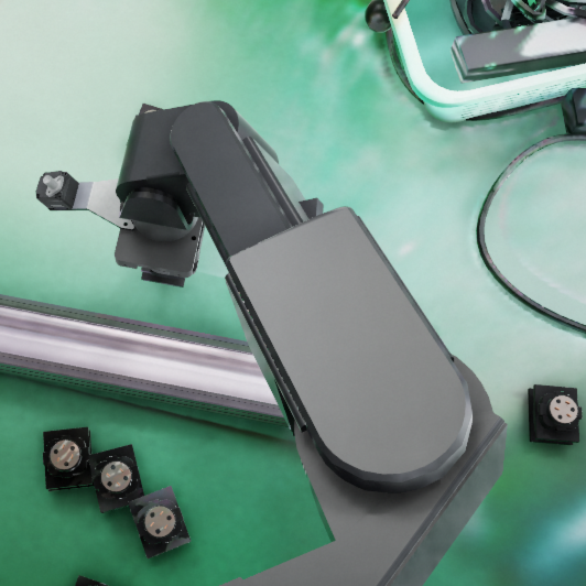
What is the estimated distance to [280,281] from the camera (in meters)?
0.49

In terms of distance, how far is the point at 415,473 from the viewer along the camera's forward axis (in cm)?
42.2

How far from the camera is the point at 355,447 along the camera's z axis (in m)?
0.43

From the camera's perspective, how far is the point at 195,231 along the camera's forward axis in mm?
741

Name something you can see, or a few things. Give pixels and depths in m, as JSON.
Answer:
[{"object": "long rail", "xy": [164, 377], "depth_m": 0.832}]

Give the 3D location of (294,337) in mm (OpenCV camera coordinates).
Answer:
(1, 23, 472)

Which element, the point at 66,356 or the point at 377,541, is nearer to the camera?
the point at 377,541

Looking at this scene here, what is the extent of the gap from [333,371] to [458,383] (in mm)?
62

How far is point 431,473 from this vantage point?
0.42 metres

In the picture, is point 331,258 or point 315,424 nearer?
point 315,424

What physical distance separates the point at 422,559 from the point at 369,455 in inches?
2.41

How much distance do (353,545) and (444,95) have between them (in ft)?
1.82

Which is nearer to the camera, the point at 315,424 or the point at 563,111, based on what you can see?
the point at 315,424

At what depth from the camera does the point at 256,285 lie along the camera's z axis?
49.4 cm

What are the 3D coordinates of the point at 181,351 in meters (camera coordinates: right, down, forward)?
(-0.105, 0.055, 0.842)

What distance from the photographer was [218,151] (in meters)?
0.59

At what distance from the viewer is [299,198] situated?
1.966ft

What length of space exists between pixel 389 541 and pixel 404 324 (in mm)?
109
